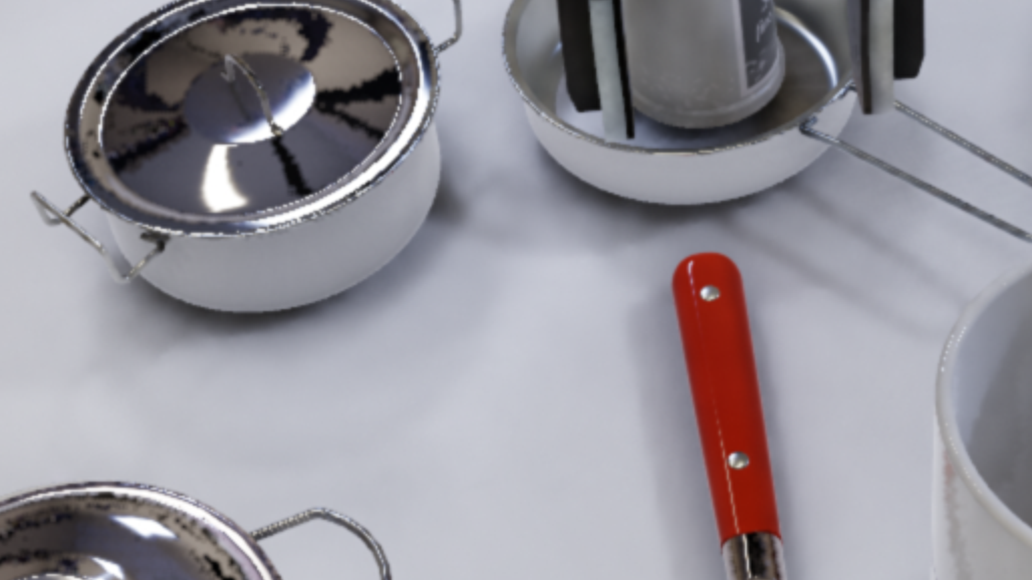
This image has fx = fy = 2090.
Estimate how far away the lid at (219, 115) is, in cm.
54.3
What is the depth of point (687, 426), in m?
0.499
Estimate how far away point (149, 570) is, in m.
0.396
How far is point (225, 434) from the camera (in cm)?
51.8
